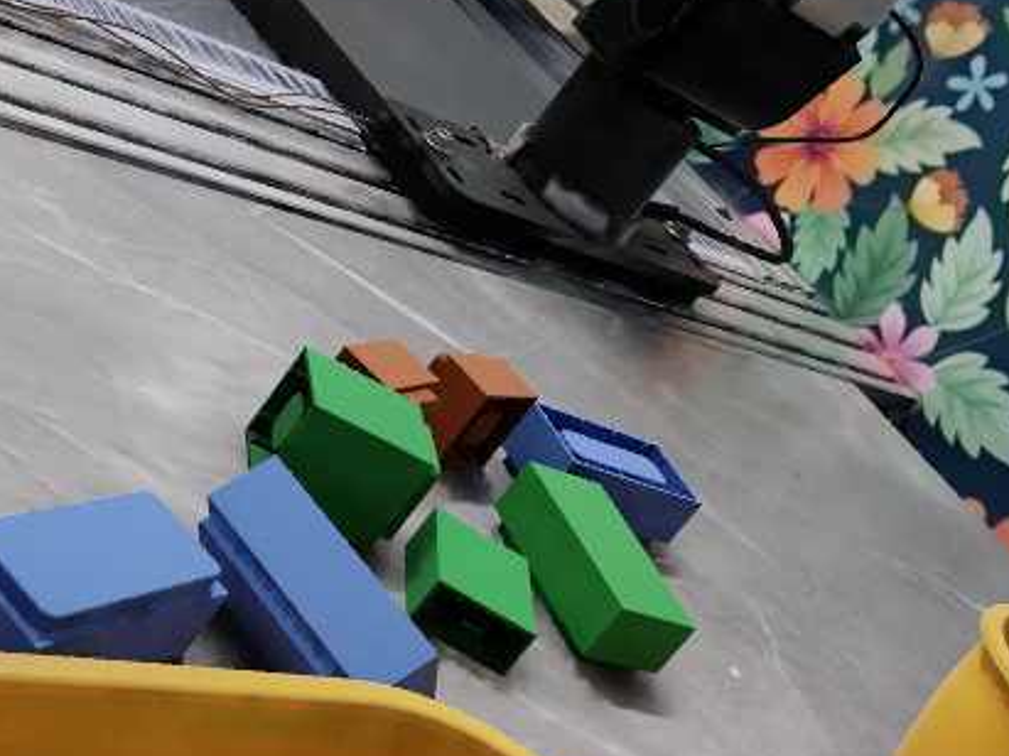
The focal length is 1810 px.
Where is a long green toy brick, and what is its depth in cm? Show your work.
Location: (536, 511)
Endpoints: (521, 471), (654, 672)
Size in pixels = sqrt((654 - 521)^2 + (672 - 471)^2) = 241 px
Physical size: about 7.2 cm
Distance from the camera = focal length * physical size / size in pixels = 1810 * 7.2 / 241 = 54.1 cm
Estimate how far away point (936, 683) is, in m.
0.684
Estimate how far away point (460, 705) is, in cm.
45.9
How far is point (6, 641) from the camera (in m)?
0.344
